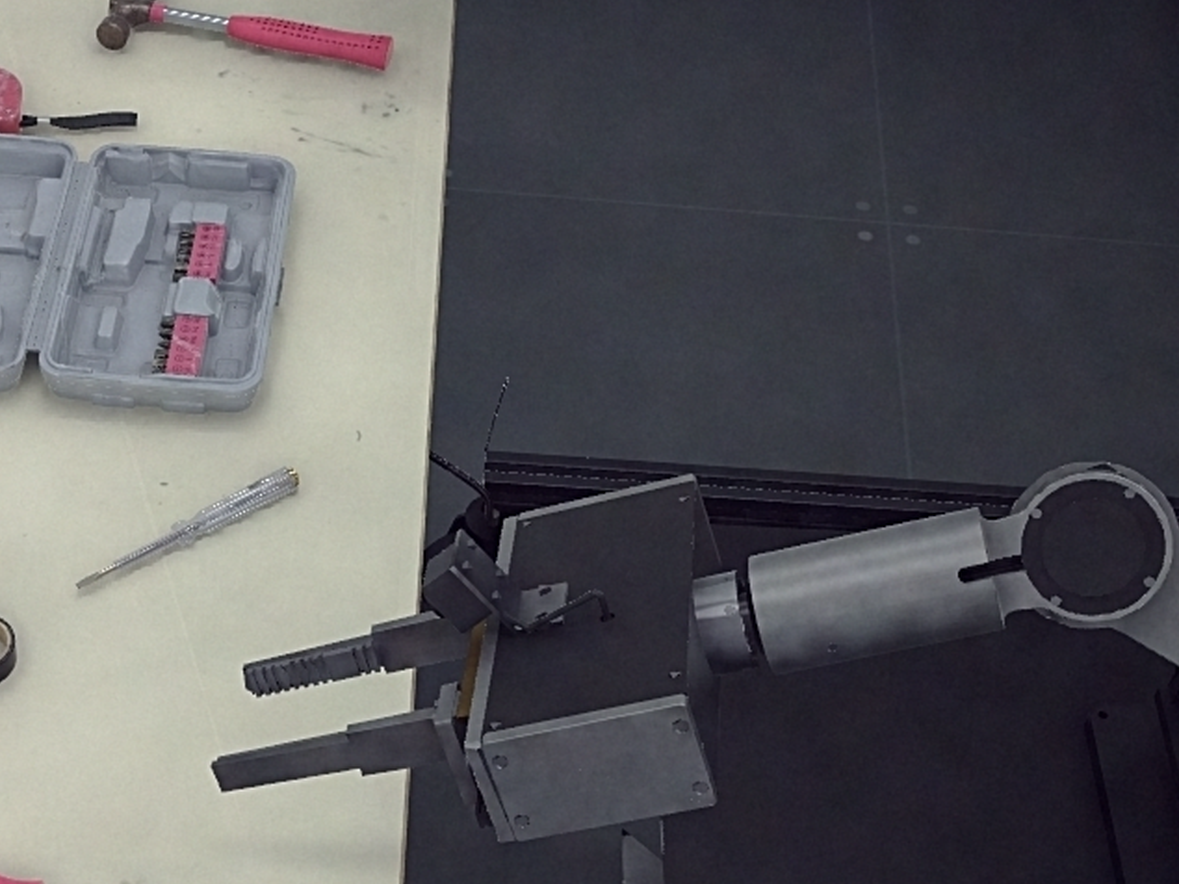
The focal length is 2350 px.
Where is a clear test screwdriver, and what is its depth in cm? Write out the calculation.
Position in the image: (236, 507)
Endpoints: (76, 586), (296, 474)
Span in the image = sqrt((296 - 76)**2 + (586 - 474)**2) = 247 px
Real span ~ 13.2 cm
Depth = focal length * real span / span in the image = 2350 * 13.2 / 247 = 125.6 cm
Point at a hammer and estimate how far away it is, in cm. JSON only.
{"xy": [372, 52], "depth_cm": 144.3}
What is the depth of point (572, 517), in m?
0.910
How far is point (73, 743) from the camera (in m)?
1.111
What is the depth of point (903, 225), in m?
2.488
